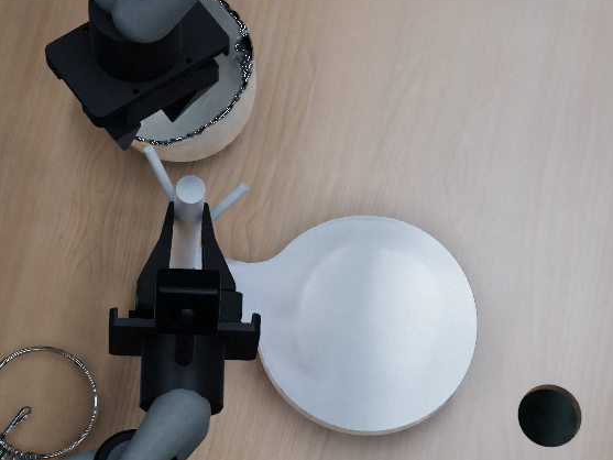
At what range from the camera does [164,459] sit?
1635 mm

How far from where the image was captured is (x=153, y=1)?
1.49 meters

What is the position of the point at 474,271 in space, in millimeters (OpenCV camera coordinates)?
(133, 33, 1975)

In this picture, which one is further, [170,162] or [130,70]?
[170,162]

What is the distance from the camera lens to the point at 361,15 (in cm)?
202.6

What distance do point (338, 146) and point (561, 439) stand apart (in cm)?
66.3

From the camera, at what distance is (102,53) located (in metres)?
1.54

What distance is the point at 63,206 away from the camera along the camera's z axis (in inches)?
77.47

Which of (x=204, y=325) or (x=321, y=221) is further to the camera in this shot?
(x=321, y=221)

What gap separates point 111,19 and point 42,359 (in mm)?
476

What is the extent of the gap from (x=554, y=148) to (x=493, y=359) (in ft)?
0.60

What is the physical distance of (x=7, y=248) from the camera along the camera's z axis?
195.6 cm

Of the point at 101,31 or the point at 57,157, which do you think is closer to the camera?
the point at 101,31

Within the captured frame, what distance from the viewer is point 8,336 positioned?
6.357ft

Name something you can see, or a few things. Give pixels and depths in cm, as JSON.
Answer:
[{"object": "white peg stand", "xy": [392, 343], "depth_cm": 191.3}]

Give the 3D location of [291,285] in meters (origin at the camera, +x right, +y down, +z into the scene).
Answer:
(-0.012, 0.043, 1.918)

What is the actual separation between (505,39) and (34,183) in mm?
399

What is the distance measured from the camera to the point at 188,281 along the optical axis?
1.60 metres
